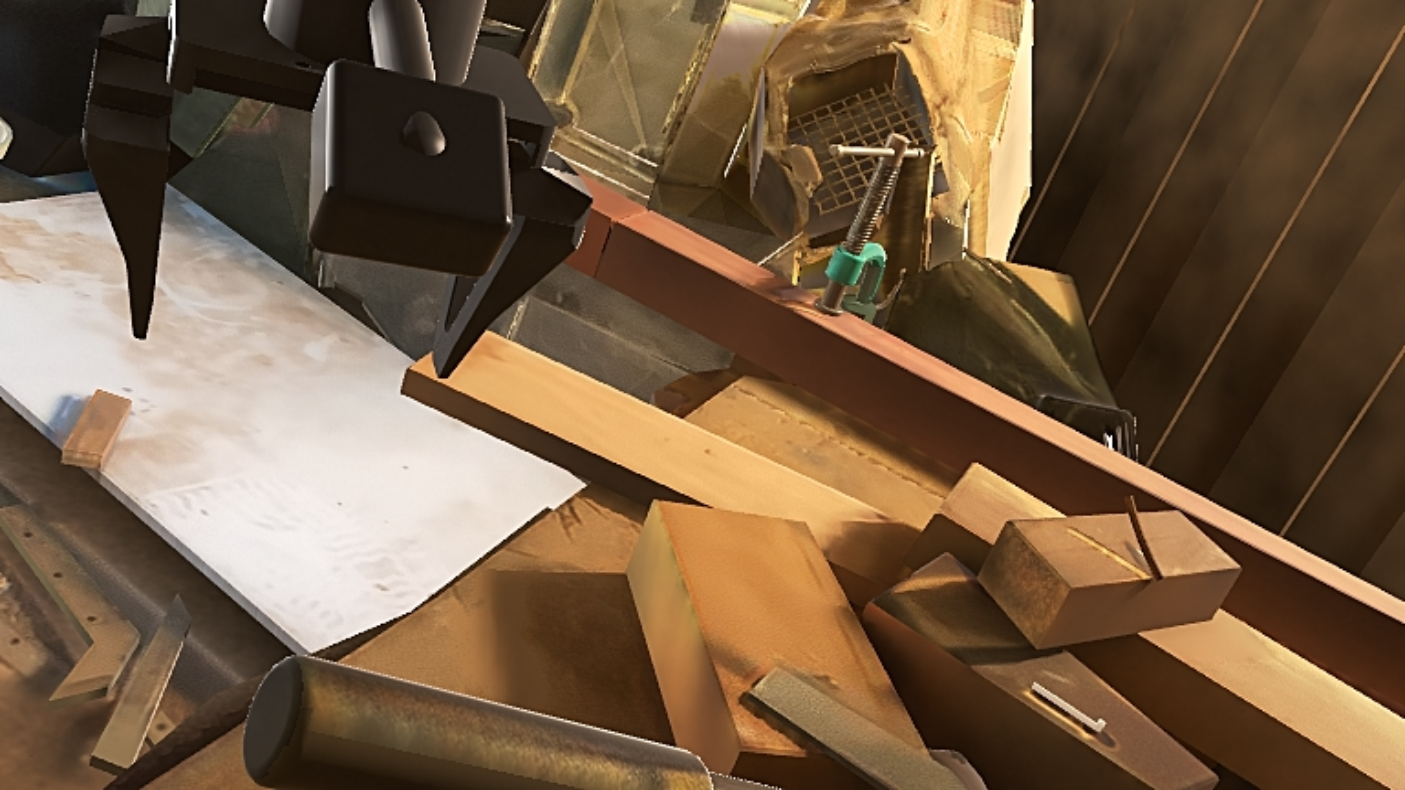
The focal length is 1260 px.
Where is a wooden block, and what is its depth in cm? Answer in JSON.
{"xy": [1186, 586], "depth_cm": 58.6}
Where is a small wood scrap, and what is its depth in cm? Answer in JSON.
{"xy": [97, 447], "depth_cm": 152.9}
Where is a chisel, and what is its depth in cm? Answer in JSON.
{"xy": [857, 745], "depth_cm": 45.6}
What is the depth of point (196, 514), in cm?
152.2
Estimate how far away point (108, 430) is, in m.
1.560
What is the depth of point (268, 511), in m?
1.571
